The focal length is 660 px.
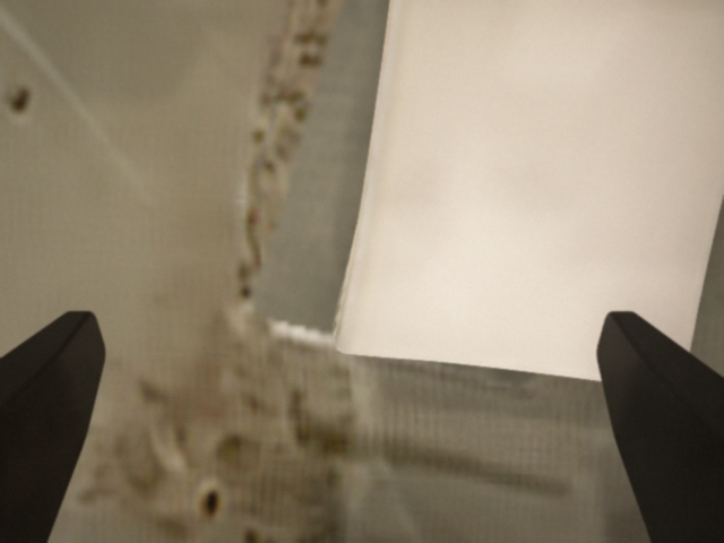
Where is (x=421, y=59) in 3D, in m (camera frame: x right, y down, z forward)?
(0.014, -0.049, 0.153)

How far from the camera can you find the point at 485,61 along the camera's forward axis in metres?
0.153

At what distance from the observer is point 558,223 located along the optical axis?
0.156 meters

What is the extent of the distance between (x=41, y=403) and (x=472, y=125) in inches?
4.22

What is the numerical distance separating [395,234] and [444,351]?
0.100ft

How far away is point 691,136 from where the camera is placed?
153 millimetres

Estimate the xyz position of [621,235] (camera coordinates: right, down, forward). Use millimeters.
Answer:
(61, -8, 156)

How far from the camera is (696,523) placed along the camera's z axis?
0.087m

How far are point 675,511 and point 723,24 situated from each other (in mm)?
114

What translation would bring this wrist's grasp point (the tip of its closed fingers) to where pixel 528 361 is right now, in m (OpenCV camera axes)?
(0.042, 0.011, 0.045)

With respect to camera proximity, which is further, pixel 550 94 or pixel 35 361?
pixel 550 94

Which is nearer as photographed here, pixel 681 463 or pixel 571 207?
pixel 681 463

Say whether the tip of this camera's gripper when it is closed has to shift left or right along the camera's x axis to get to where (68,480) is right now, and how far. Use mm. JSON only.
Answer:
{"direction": "left", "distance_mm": 44}

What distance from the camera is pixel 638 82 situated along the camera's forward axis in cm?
15.3

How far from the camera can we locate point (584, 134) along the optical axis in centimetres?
15.4

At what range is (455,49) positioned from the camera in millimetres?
153

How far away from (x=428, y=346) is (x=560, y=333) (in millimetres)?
32

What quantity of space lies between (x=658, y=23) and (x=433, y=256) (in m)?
0.074

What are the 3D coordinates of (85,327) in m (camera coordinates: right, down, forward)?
(-0.045, 0.009, 0.107)

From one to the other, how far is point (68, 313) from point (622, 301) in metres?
0.120

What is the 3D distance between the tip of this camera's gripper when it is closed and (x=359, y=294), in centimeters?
4.5

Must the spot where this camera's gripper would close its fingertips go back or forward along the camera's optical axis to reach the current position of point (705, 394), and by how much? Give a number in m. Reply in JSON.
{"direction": "back", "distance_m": 0.026}

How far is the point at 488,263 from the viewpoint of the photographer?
0.516 feet

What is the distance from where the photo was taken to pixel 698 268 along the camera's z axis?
0.157 metres

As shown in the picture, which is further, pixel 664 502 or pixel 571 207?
pixel 571 207
